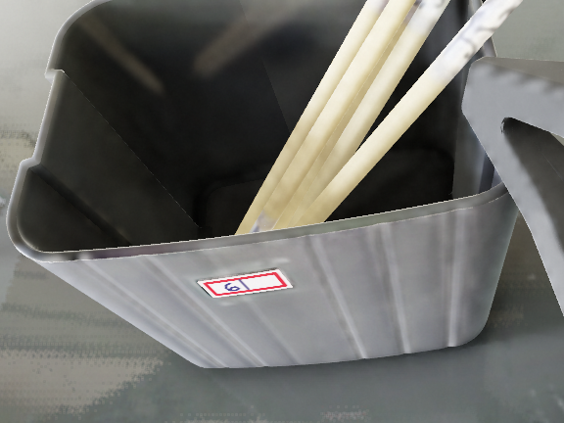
What depth would a depth sensor at the camera report for the wooden chopstick at (498,12)? Give it in cm. Tell me briefly.
It's about 15.2 centimetres away.
How far apart are the spot at (90,172) and the wooden chopstick at (498,12) in real space, point to point? Give it in cm. Tell me briefly.
It's about 14.1 centimetres.
Which lies at a shorter distance from the camera: the spot at (38,74) or the spot at (279,381)? Tell me briefly.
Pretty sure it's the spot at (279,381).
If I'm looking through this camera, how far away is the spot at (90,172)? Give it in cm. Tell me briefly.
I'd estimate 20.4 centimetres.
Next, the distance between the spot at (279,381) and the spot at (38,74). Give it in cm. Tell me briefly.
Somewhere around 27.6 centimetres.
Find the distance between the spot at (301,229) and the camera. Give it in cm. Tell me briefly.
14.2 centimetres or so.
I need to know: is the spot at (418,90) nearer the camera than the spot at (145,221) is? Yes or no?
yes
Camera-to-spot at (42,98) range? Give it in cm. Tell me briefly.
Around 38.2 centimetres.
